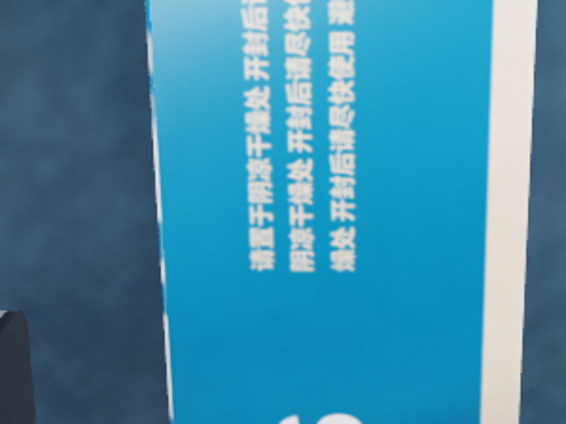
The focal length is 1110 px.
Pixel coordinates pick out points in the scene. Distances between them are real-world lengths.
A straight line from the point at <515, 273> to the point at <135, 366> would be 5 inches long.
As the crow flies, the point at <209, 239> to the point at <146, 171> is 4 inches.
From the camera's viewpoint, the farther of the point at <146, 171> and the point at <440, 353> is the point at <146, 171>.
